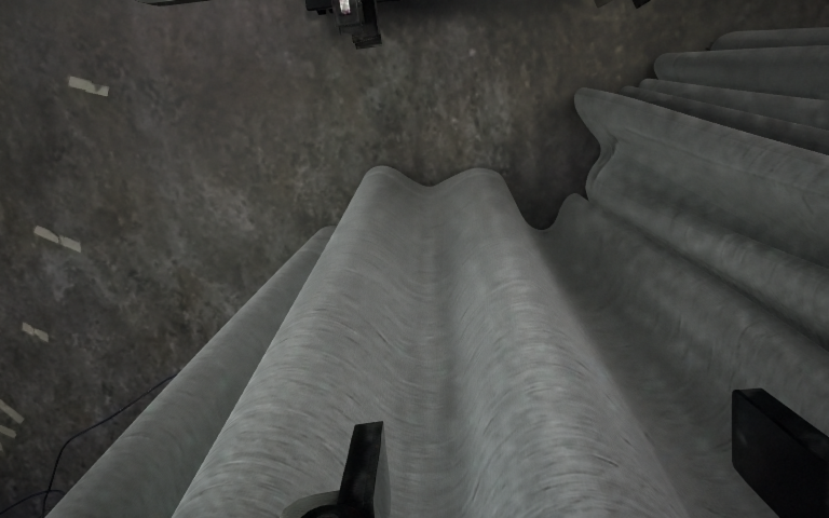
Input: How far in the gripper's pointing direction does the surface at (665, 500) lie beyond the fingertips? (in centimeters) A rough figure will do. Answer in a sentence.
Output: The forward distance from the fingertips along the gripper's pointing direction to the surface at (665, 500) is 16cm.
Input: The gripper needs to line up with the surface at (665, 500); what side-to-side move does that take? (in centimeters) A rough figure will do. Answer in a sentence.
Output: For the fingers to line up with the surface at (665, 500), the hand should shift 11cm right.
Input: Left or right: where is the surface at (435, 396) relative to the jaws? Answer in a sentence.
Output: Horizontally, the surface at (435, 396) is offset from the gripper to the left.
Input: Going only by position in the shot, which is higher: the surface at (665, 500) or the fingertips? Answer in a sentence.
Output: The fingertips are higher in the shot.
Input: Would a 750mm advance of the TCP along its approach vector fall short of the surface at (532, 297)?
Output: No.
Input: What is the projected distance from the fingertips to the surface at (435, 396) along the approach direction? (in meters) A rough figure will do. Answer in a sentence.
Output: Along the gripper's pointing direction, the surface at (435, 396) lies ahead of the fingertips by 0.36m.
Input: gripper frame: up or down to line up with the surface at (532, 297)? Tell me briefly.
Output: Go down.
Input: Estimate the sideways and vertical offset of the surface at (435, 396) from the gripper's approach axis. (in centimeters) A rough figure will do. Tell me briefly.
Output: The gripper should go 1cm left and 15cm down.
